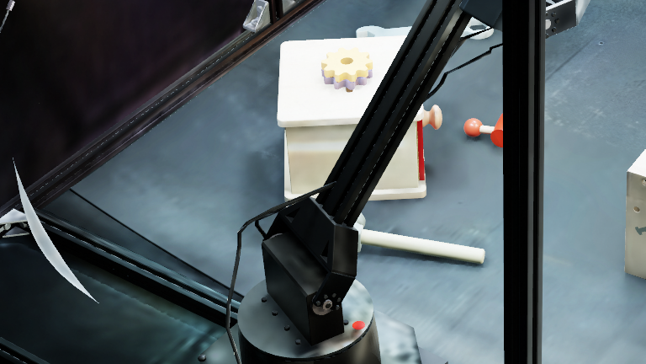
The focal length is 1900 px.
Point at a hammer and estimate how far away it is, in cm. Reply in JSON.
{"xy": [408, 243], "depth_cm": 192.1}
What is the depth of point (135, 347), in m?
1.85
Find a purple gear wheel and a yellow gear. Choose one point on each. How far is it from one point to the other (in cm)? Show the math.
Purple gear wheel: pixel (353, 84), depth ≈ 197.9 cm
Yellow gear: pixel (352, 61), depth ≈ 199.9 cm
Difference in the image plane ≈ 2.5 cm
Depth difference = 199.9 − 197.9 = 2.0 cm
Straight-line distance = √(difference in the image plane² + depth difference²) = √(2.5² + 2.0²) = 3.2 cm
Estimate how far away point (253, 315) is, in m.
1.72
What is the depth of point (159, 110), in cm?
214.4
